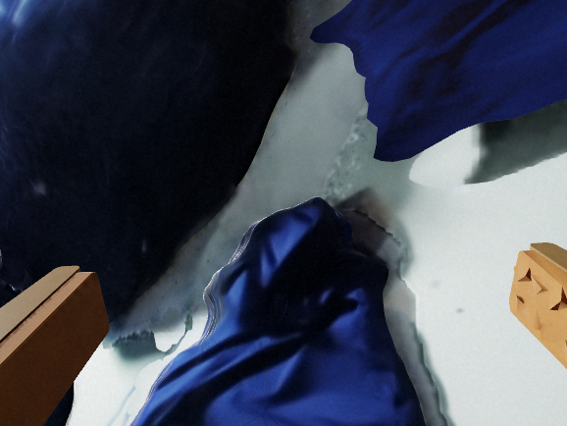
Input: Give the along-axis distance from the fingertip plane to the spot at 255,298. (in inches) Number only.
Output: 13.3
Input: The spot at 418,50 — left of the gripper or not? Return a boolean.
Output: false
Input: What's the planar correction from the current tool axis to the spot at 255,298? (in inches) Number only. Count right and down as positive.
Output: -1.6, +8.4
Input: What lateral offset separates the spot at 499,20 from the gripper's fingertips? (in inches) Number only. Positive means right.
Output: +8.3
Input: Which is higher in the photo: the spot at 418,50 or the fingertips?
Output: the spot at 418,50
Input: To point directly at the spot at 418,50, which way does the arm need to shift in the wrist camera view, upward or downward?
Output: up
